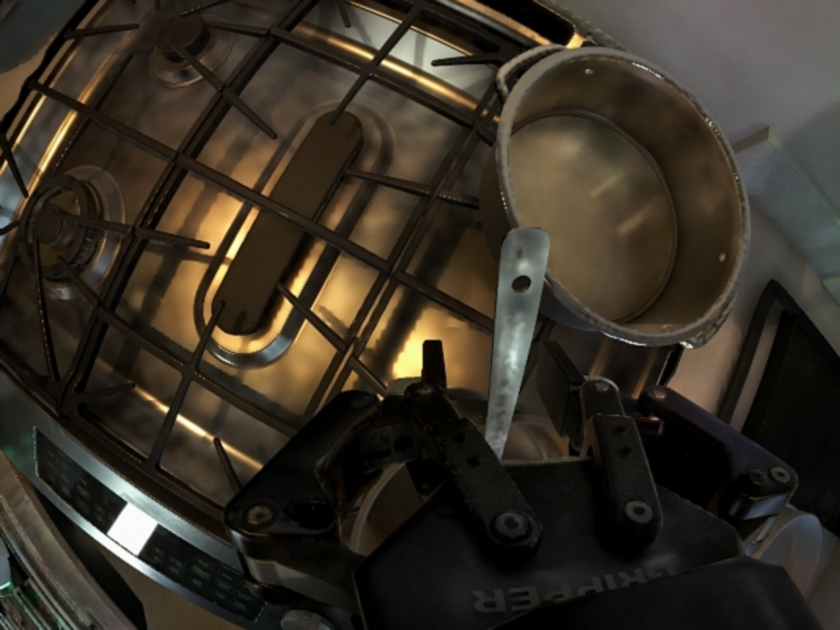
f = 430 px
Question: Measure the sideways offset of the steel utensil at pixel (511, 341) from the jaws. (Unit: centimeters)
Answer: Right by 1.2 centimeters.

Question: Along the gripper's pointing direction, would the steel pot at pixel (638, 197) lie beyond a 50 centimeters advance?
Answer: No.

Question: fingertips to pixel (743, 250), full move in tool frame pls
(Unit: centimeters)
Answer: Right by 22.6 centimeters; up by 3.2 centimeters; forward by 11.1 centimeters.

Question: What's the left-right separation from the fingertips to the steel pot at pixel (638, 197)? (Unit: centimeters)
Answer: Right by 17.7 centimeters.

Question: How far do I need to slide sideways to line up with pixel (242, 450)? (Unit: centimeters)
Answer: Left by 19.9 centimeters.

Question: With respect to the gripper, is pixel (118, 483) located on the left or on the right?
Answer: Left.

